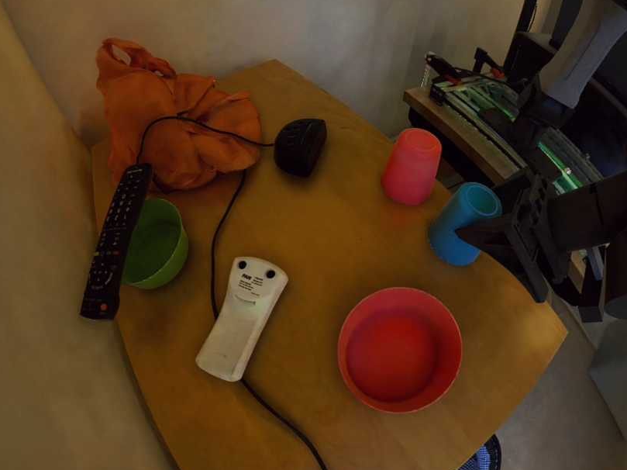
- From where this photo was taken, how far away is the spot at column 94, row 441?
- Roughly 153 mm from the viewpoint.
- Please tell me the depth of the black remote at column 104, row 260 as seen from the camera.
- It's roughly 261 mm from the lens.
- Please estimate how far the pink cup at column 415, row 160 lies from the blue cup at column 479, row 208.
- That's roughly 93 mm.
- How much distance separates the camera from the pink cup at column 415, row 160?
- Depth: 316 mm.
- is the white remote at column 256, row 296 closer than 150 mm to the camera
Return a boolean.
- false
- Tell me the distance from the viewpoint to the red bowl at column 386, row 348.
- Depth: 279 mm.
